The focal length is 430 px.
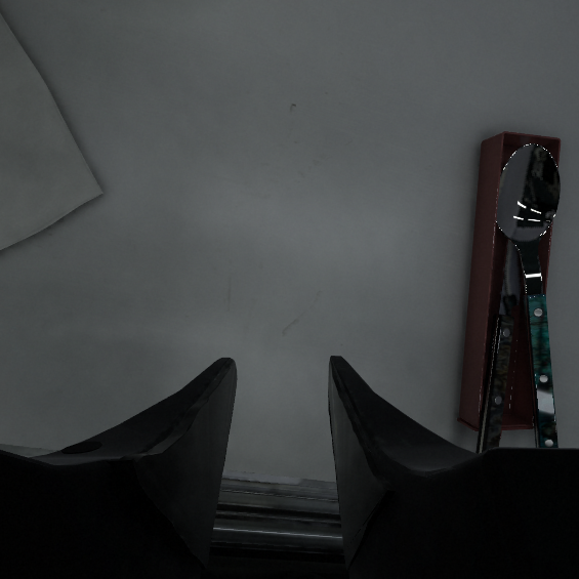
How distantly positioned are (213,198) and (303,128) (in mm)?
74

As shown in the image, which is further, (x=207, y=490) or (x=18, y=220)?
(x=18, y=220)

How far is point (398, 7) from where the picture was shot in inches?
11.44

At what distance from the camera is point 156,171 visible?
0.263 metres

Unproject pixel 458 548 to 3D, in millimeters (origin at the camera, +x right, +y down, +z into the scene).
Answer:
(15, 24, 39)

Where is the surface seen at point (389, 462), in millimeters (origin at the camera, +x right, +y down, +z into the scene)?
(15, 26, 65)

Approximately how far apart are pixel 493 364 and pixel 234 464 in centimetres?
19.0

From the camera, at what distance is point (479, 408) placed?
11.79 inches

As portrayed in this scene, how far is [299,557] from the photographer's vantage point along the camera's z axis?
298 millimetres

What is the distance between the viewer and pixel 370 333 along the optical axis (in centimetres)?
30.2

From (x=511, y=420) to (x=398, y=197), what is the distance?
18.3 centimetres

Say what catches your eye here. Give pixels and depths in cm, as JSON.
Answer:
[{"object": "teal handled spoon", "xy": [533, 183], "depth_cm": 29.8}, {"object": "brown handled utensil", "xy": [492, 402], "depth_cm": 29.4}]

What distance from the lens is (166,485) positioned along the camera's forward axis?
0.244 feet

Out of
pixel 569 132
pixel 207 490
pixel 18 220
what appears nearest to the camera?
pixel 207 490

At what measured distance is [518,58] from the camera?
0.313 metres

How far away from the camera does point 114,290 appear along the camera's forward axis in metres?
0.262

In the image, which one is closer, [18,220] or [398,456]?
[398,456]

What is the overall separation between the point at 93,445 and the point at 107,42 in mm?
257
